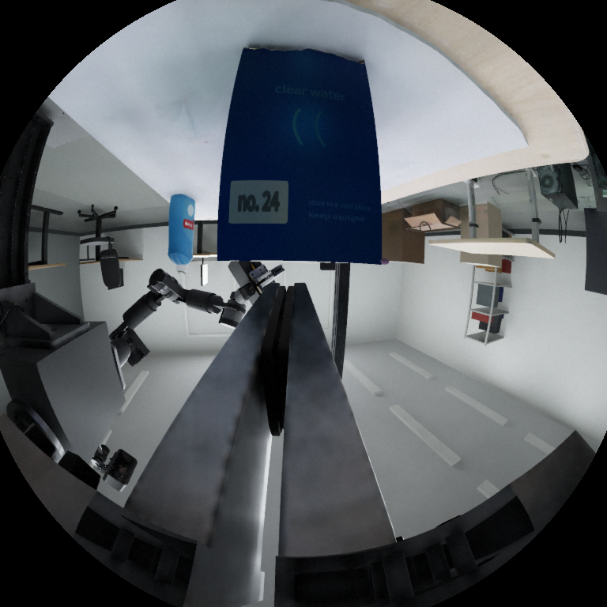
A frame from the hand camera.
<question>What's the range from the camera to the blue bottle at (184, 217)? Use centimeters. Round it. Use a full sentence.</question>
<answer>Along the camera's viewing axis, the blue bottle at (184, 217) is 46 centimetres out.</answer>
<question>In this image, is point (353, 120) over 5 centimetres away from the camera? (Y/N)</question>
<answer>Y</answer>
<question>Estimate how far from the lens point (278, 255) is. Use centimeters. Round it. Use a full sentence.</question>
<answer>From the lens, point (278, 255) is about 12 centimetres away.</answer>
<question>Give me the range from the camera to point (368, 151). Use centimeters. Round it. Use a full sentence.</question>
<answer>The camera sees point (368, 151) at a depth of 11 centimetres.</answer>
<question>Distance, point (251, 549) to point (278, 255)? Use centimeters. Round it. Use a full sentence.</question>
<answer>Taking depth into account, point (251, 549) and point (278, 255) are 11 centimetres apart.</answer>
